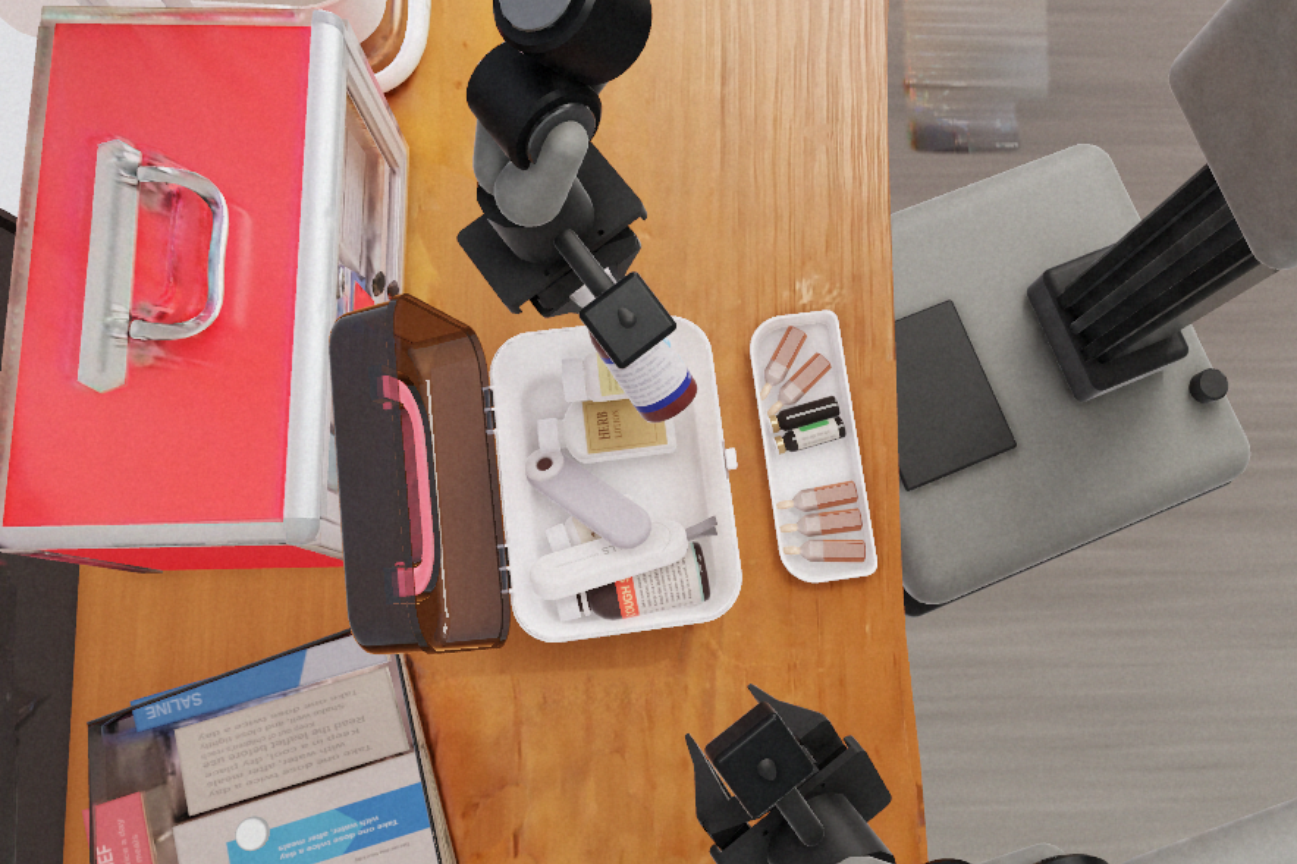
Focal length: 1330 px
**Question:** What's the carton near <330, 720>'s width?
**Answer:** 56 mm

**Question:** Range to the dark brown bottle near <614, 596>?
**Answer:** 974 mm

**Question:** Guess the length of the carton near <330, 720>.
**Answer:** 145 mm

**Question:** If you stretched a string from the dark brown bottle near <614, 596> straight to the blue carton near <159, 715>, how long would it be?
**Answer:** 312 mm

**Question:** Estimate the distance between the camera and the carton near <330, 720>.
**Answer:** 892 mm

